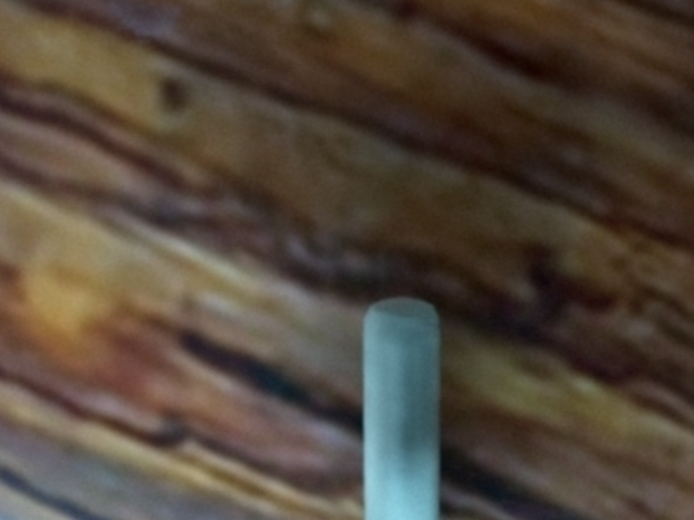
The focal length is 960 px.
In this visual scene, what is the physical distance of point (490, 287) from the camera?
0.205m

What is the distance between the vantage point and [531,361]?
0.208 meters

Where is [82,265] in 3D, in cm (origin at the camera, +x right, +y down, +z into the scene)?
(-5.6, 0.1, 21.1)

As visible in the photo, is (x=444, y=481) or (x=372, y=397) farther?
(x=444, y=481)

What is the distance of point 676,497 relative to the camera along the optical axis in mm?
213

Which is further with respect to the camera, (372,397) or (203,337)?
(203,337)

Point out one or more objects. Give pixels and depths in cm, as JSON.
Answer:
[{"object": "wooden drumstick", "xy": [410, 473], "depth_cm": 17.9}]

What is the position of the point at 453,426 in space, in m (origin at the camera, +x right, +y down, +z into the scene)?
(0.024, 0.037, 0.213)

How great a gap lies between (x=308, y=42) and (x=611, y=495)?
11.9 cm

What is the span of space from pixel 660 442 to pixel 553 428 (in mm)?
24

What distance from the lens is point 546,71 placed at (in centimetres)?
19.3

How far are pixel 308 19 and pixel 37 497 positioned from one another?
0.123m

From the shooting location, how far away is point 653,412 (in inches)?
8.20

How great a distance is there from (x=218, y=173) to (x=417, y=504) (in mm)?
79

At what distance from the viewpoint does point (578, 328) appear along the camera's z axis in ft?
0.673

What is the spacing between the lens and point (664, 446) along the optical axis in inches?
8.27

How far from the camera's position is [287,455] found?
218 millimetres
